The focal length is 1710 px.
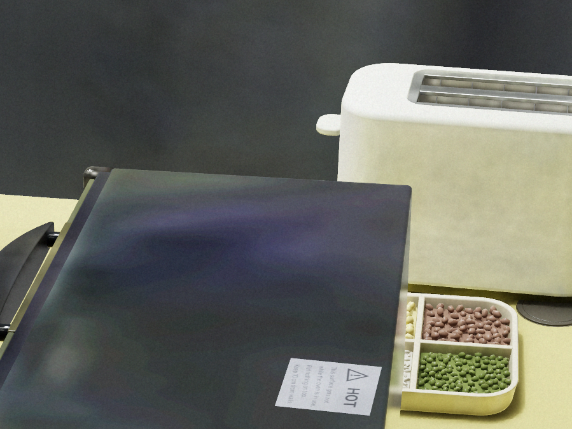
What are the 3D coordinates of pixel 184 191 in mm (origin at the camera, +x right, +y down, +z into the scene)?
(-68, -16, 1154)

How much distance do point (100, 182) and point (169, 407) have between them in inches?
11.69

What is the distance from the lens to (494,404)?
4.208ft

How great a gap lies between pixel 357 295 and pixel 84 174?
0.257 meters

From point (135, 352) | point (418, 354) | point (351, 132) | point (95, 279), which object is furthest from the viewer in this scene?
point (351, 132)

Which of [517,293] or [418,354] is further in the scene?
[517,293]

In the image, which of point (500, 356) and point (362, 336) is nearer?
point (362, 336)

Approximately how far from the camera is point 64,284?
3.379 feet

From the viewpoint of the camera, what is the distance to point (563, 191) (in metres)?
1.399

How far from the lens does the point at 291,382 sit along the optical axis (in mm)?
929

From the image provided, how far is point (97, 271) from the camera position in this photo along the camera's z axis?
1.046 m

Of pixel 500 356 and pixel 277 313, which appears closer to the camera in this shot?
pixel 277 313

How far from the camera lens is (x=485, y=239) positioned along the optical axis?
4.684 feet

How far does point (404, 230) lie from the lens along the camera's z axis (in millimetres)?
1104

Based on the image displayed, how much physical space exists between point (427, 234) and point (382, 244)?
35.6 centimetres

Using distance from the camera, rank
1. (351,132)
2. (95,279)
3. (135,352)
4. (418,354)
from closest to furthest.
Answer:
1. (135,352)
2. (95,279)
3. (418,354)
4. (351,132)

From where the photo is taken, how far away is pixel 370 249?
3.534 ft

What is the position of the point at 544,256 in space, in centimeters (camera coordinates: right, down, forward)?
(21.5, 3.5, 142.5)

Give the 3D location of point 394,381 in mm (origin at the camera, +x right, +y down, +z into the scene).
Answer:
(65, 100, 1026)

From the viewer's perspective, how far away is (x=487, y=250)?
143.1 cm

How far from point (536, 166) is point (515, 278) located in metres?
0.103

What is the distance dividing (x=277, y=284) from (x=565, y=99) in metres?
0.489

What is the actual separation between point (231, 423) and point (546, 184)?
1.892 ft
